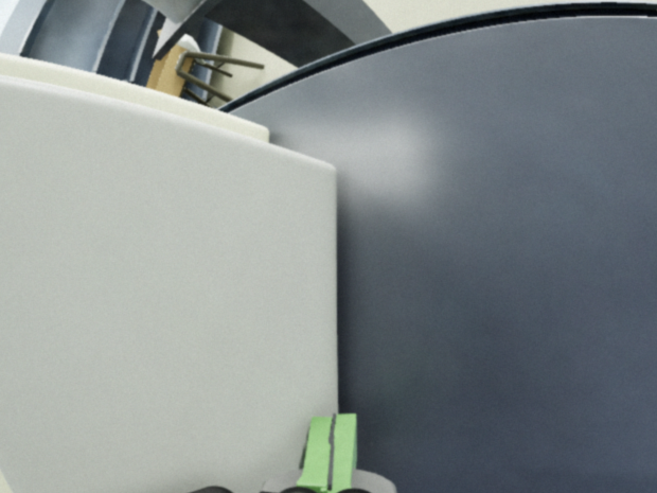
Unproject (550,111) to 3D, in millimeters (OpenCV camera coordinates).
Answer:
(66, -40, 67)

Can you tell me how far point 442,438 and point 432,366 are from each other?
2.9 centimetres

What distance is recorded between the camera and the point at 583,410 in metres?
0.059

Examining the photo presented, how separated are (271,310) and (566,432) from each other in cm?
10.1

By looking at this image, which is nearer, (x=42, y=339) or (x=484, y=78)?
(x=42, y=339)

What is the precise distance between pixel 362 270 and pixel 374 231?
0.048 feet

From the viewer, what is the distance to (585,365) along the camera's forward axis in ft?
0.200

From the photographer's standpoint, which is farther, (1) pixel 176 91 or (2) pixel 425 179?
(1) pixel 176 91

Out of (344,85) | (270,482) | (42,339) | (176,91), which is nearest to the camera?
(42,339)

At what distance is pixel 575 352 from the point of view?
63mm

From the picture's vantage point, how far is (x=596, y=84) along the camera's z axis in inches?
2.21

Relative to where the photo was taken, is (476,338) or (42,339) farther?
(476,338)

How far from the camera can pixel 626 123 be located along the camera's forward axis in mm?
52

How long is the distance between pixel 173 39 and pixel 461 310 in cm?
37.4

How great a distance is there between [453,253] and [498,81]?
0.192 ft

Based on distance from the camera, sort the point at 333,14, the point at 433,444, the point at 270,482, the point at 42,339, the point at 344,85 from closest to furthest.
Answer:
the point at 42,339 → the point at 270,482 → the point at 433,444 → the point at 344,85 → the point at 333,14

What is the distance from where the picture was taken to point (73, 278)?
0.044 m

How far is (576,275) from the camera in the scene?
6.5 cm

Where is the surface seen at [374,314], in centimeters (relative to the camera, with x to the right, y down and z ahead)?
(1.6, 2.4, 10.5)

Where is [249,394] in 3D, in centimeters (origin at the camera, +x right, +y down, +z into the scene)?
(-2.3, 4.2, 7.8)

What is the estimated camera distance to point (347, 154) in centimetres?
11.2

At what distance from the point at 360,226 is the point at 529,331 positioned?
0.220 ft

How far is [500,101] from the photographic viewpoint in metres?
0.076
